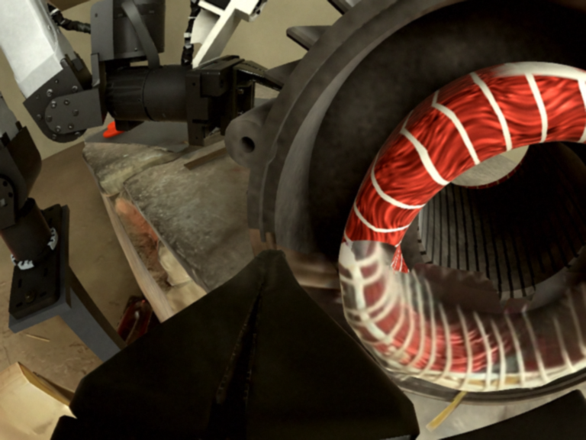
Between the point at [397, 351] and the point at [467, 256], the more distant from the lens is the point at [467, 256].
Looking at the point at [447, 192] and the point at [473, 15], the camera sits closer to the point at [473, 15].
Measured in 3D, the distance from the point at [447, 192] to the point at [397, 351] is 139 mm.
Between the point at [207, 20] and the point at [381, 124], the greater distance from the camera belongs to the point at [207, 20].
Relative to the camera, the point at [221, 76] sits at a depth of 203 mm.
The distance of the point at [381, 124] from the point at [473, 15] is about 59 mm.
The straight-line distance between the point at [221, 76] and the point at [467, 256] is 210 mm.
